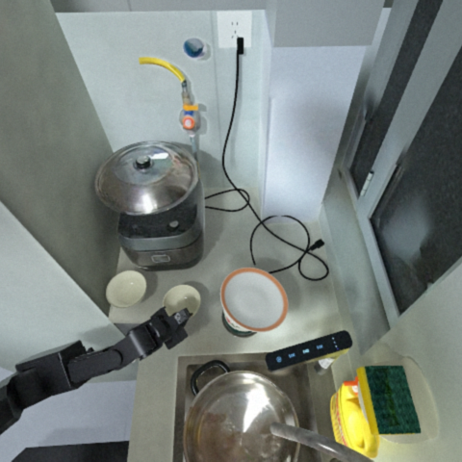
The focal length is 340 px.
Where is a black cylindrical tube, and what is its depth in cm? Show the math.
Location: (340, 344)
Endpoints: (269, 371), (351, 347)
Size in pixels = √((351 − 269)² + (371 − 347)²) = 85 px
Physical size ≈ 18.6 cm
Distance = focal length × physical size / size in pixels = 340 × 18.6 / 85 = 74.4 cm
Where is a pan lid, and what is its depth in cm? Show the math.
Location: (159, 187)
Endpoints: (97, 194), (196, 161)
Size in pixels = √((196 − 97)² + (194 − 161)²) = 104 px
Physical size ≈ 30.1 cm
Distance = focal length × physical size / size in pixels = 340 × 30.1 / 104 = 98.4 cm
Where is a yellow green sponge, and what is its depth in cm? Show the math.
Location: (398, 414)
Endpoints: (363, 406), (410, 395)
Size in pixels = √((410 − 363)² + (406 − 395)²) = 48 px
Physical size ≈ 8.3 cm
Distance = focal length × physical size / size in pixels = 340 × 8.3 / 48 = 58.8 cm
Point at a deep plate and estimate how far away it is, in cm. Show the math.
Location: (242, 295)
Endpoints: (229, 274), (279, 325)
Size in pixels = √((279 − 229)² + (325 − 274)²) = 71 px
Physical size ≈ 19.6 cm
Distance = focal length × physical size / size in pixels = 340 × 19.6 / 71 = 93.9 cm
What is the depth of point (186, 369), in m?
0.975
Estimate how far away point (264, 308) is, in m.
0.949
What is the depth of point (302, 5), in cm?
67.2
